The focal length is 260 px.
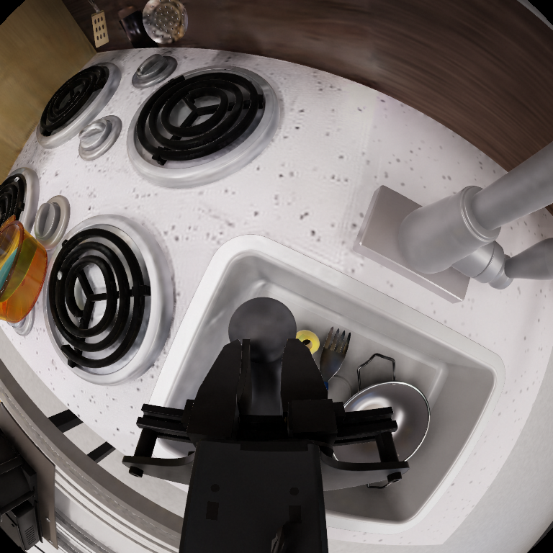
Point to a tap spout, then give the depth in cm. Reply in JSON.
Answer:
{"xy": [533, 181], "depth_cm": 5.1}

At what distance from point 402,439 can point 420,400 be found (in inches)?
1.90

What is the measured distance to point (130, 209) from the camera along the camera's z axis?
0.576 ft

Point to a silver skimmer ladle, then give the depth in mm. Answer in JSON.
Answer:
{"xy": [176, 36], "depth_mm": 130}

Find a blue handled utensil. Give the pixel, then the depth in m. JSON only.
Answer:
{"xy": [329, 358], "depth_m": 0.215}

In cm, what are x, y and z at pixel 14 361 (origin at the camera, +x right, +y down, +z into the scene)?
(-132.7, 43.3, 76.5)

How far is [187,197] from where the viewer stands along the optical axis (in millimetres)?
174

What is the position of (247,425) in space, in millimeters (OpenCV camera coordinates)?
(-11, 56, 84)

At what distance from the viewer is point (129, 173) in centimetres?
18.0

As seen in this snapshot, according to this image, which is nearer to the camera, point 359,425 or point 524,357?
point 359,425

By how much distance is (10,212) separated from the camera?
16.4cm

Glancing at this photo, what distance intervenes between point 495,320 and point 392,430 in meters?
0.157

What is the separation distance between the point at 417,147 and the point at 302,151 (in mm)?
101

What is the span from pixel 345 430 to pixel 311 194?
0.145 meters

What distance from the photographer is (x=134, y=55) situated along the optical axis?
20.5 cm

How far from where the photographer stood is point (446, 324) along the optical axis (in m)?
0.157

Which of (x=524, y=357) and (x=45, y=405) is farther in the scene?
(x=45, y=405)

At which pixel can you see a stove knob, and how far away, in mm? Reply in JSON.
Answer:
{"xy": [88, 135], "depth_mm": 174}

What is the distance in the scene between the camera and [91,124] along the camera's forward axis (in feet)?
0.548

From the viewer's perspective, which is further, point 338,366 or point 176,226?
point 338,366

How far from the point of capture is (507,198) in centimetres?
6.7
